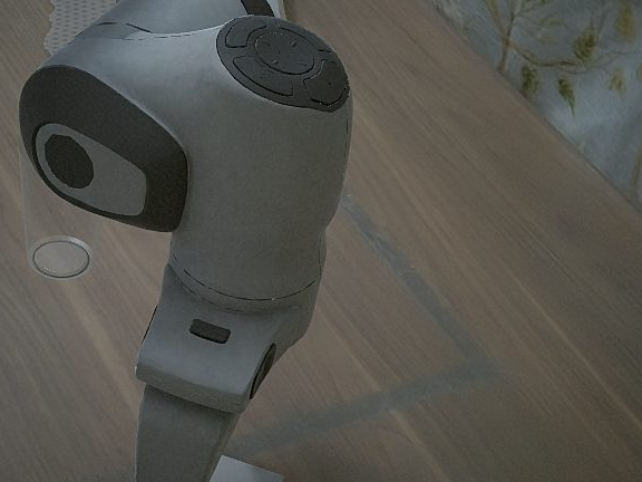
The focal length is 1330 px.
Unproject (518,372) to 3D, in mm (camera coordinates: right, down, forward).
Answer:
(152, 100, 1023)

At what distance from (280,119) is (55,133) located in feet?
0.412

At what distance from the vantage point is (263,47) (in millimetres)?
665

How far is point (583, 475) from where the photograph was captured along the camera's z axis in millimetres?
954

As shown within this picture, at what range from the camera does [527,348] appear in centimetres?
104.4

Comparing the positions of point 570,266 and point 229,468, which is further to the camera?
point 570,266

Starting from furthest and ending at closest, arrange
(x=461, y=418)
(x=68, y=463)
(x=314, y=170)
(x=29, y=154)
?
1. (x=461, y=418)
2. (x=68, y=463)
3. (x=29, y=154)
4. (x=314, y=170)

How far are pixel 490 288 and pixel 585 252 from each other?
10.8cm

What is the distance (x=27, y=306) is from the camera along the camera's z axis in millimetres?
988

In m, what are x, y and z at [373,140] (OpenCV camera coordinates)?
(0.048, -0.092, 1.220)

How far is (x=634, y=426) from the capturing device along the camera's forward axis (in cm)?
99.9

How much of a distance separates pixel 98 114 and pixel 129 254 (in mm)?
381

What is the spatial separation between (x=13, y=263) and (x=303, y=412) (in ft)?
0.836

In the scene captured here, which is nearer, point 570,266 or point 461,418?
point 461,418

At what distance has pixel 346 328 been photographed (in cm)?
102.7

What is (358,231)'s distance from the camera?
44.00 inches

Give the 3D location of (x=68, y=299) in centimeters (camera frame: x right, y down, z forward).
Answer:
(-19.0, 4.4, 100.0)

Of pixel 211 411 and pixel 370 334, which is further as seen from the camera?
pixel 370 334

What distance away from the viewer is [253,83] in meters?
0.647

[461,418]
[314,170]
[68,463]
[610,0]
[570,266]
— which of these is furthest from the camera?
[610,0]

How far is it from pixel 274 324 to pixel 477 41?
0.714 meters

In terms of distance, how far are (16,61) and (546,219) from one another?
1.645 ft

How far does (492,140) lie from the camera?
1.252 meters
